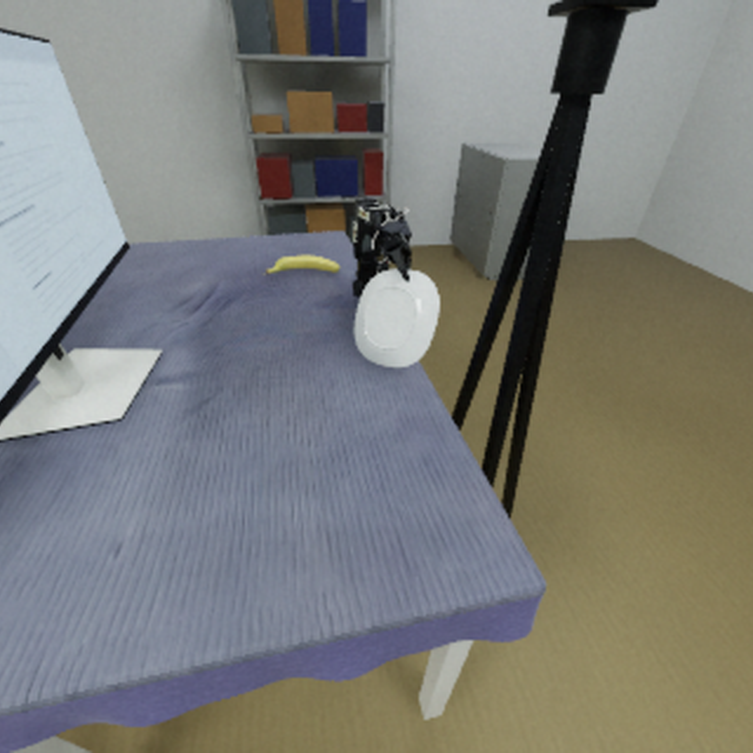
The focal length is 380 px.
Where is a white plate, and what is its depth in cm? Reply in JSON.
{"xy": [401, 318], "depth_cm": 75.1}
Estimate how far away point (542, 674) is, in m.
0.981
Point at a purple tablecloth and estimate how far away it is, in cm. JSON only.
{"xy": [41, 725], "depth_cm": 39.6}
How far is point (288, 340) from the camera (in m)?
0.887
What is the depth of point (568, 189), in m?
0.581
